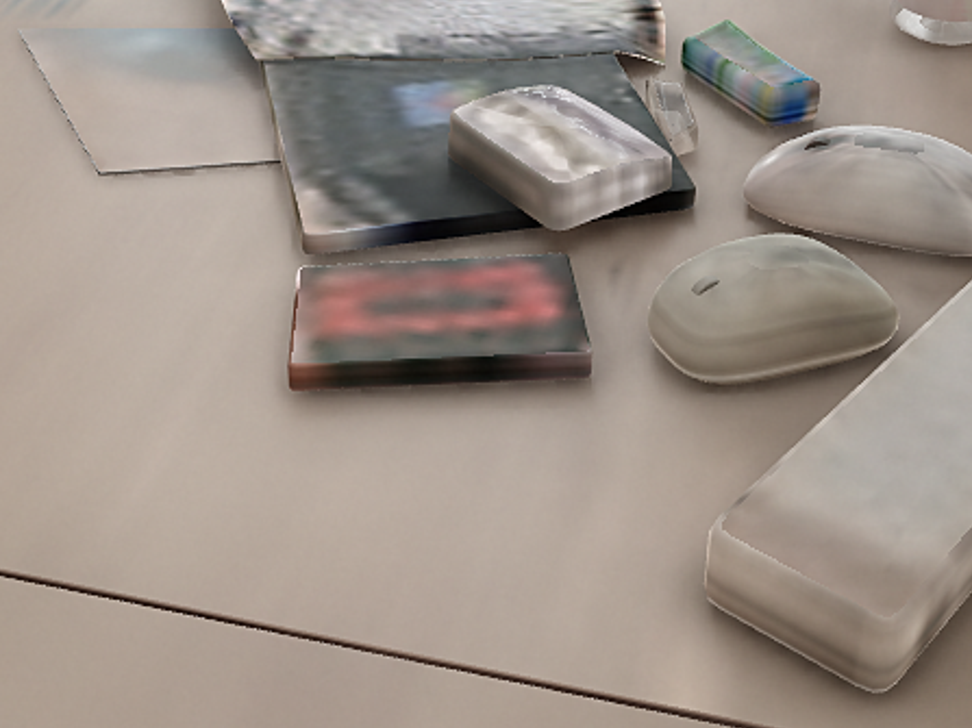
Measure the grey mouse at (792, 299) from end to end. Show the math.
Real size ≈ 9.8 cm
Endpoints: (650, 335), (871, 280)
Apparent size = √((871 - 650)² + (335 - 280)²) = 228 px
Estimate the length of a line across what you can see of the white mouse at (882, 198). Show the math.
Real size ≈ 5.8 cm
Endpoints: (874, 242), (897, 128)
Apparent size = √((897 - 874)² + (242 - 128)²) = 116 px
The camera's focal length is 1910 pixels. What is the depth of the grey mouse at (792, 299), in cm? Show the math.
Depth = focal length × real size / apparent size = 1910 × 9.8 / 228 = 82.1 cm
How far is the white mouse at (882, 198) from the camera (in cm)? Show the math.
Depth = focal length × real size / apparent size = 1910 × 5.8 / 116 = 95.5 cm
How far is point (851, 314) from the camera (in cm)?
79.4
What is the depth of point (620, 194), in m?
0.881
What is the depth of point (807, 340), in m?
0.788
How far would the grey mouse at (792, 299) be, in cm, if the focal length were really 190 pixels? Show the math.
Depth = focal length × real size / apparent size = 190 × 9.8 / 228 = 8.2 cm
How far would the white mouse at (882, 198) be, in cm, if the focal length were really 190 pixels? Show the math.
Depth = focal length × real size / apparent size = 190 × 5.8 / 116 = 9.5 cm
